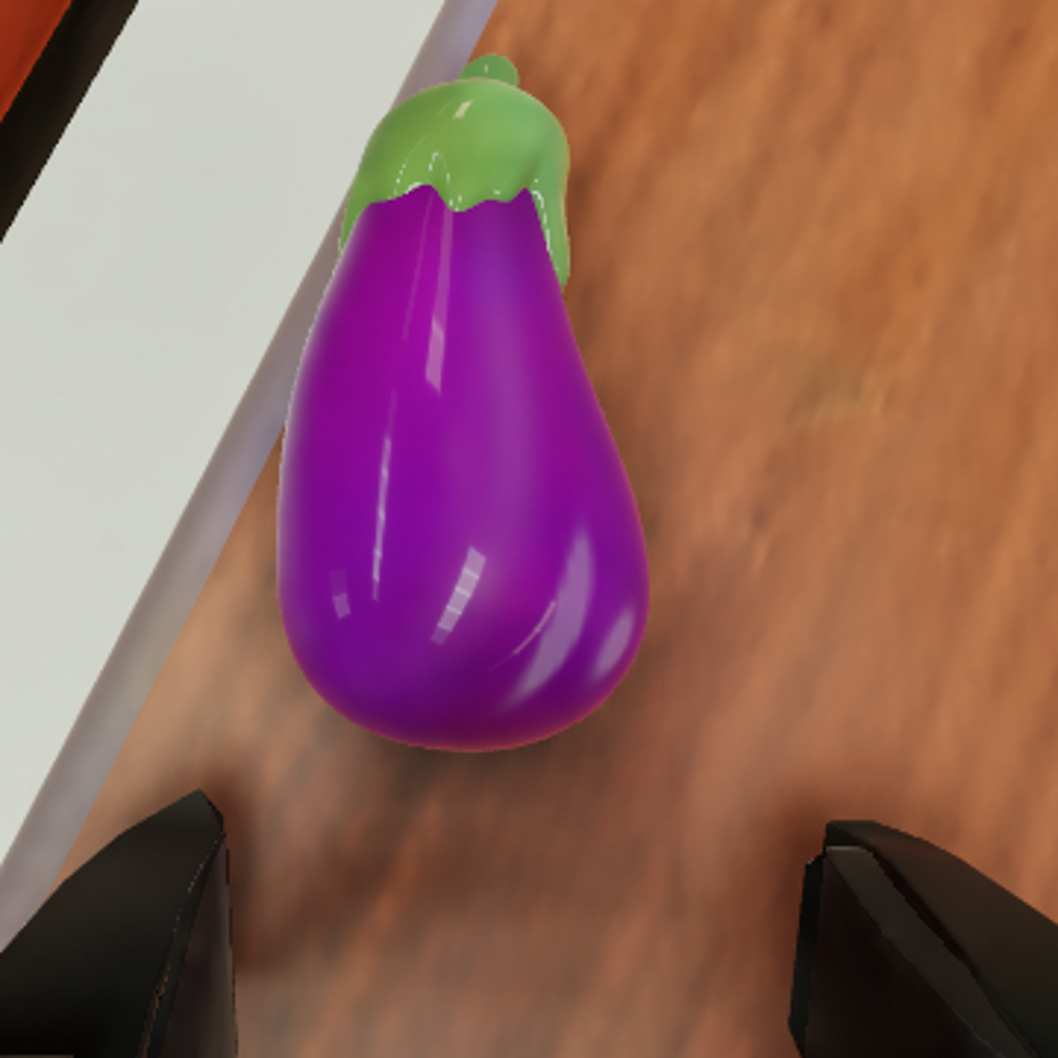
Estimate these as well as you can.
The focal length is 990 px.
The physical width of the purple eggplant comes out to 3.3 centimeters.
Based on the photo, the length of the purple eggplant is estimated at 6.8 centimeters.
The purple eggplant has a depth from the camera of 9.4 centimeters.
